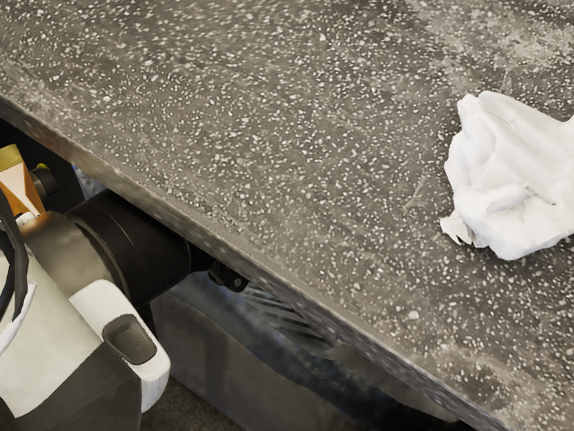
**What is the depth value of the spot at pixel [308, 94]? No need to be exact.**
about 78 cm

**Quick one: depth of the white crumpled tissue seen at [492, 203]? No need to be exact.**
about 69 cm

**Give me the depth of the spot at pixel [32, 54]. No need to be exact.**
about 77 cm

**Of the spot at pixel [262, 350] and the spot at pixel [255, 255], which lies nearer to the camera?**
the spot at pixel [255, 255]

**How far is the spot at pixel [82, 56] from where the picture was taken? No need to be exact.**
about 78 cm

**Compute the depth of the spot at pixel [269, 42] in camera coordinates. No need to be exact.**
about 79 cm

**The spot at pixel [571, 286] is how far from the camera? No need to be exact.**
about 75 cm

